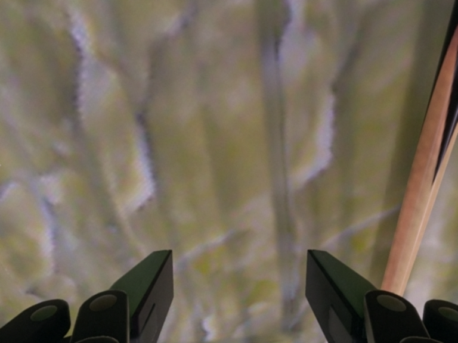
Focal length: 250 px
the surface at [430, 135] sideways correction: right by 4 in
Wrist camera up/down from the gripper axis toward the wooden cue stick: up
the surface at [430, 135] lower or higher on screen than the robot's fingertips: higher
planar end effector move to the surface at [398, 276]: right by 4 in; down by 2 in
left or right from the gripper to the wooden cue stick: right
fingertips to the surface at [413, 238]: 5 in
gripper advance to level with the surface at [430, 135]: 2 in
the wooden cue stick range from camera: 5 in
